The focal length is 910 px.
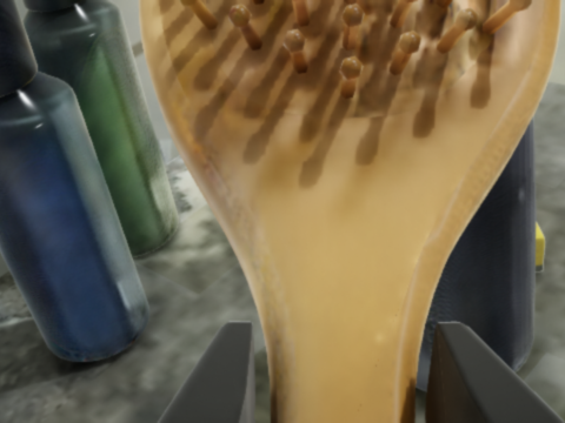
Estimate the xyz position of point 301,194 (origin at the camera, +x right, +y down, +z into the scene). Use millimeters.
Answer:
(2, -2, 104)

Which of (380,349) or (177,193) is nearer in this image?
(380,349)

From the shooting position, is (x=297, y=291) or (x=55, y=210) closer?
(x=297, y=291)

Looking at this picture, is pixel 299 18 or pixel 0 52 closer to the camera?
pixel 299 18

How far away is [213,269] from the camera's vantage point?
418mm

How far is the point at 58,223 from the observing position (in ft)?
1.106

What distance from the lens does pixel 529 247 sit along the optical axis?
0.306 meters

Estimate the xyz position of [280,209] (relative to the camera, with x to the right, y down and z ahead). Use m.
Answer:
(0.000, 0.000, 0.104)

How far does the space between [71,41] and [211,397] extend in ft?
1.031

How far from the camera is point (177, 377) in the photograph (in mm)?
366

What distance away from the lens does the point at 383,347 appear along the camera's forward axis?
0.321 ft

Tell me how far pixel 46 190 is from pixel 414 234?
0.248 m

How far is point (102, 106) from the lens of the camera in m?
0.386

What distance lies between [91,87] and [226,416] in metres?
0.324

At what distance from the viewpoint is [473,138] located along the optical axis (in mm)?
106

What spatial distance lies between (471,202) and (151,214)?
0.330 m

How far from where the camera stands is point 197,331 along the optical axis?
0.386 m
